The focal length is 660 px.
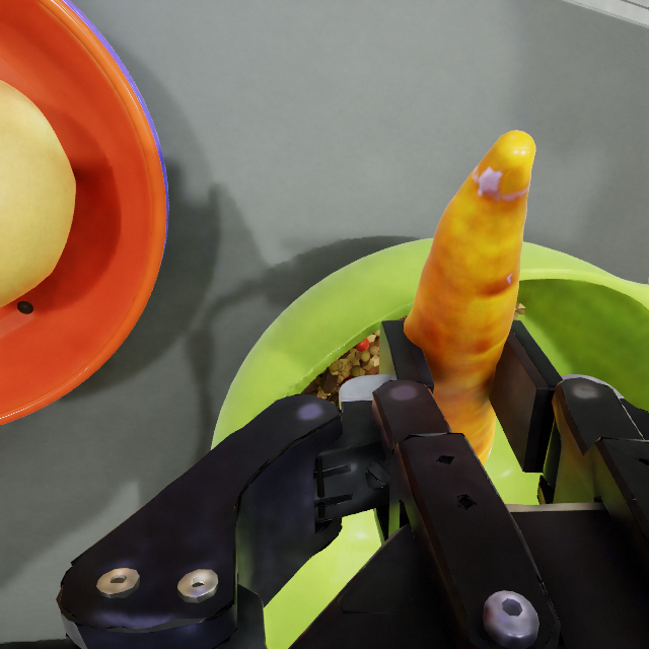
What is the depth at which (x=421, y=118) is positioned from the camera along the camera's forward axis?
0.258 m

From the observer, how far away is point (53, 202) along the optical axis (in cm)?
17.3

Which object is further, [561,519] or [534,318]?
[534,318]

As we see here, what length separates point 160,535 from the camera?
9.1cm

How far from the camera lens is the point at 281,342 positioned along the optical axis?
206 mm

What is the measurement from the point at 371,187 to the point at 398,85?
3.9 cm

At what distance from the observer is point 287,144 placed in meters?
0.247

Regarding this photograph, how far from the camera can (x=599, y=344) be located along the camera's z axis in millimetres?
280

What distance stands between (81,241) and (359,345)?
0.384ft

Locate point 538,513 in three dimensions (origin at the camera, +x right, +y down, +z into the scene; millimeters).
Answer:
(32, 28, 98)

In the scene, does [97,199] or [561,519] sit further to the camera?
[97,199]

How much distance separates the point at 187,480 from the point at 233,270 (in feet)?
0.555

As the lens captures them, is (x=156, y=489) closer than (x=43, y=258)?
No

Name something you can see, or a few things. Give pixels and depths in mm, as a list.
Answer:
- orange carrot [476,262]: 126 mm

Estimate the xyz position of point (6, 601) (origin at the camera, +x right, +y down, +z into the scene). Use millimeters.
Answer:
(-147, 128, 308)

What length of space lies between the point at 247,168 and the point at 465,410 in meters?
0.129

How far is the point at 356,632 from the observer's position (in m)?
0.079

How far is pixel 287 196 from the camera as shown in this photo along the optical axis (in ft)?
0.842
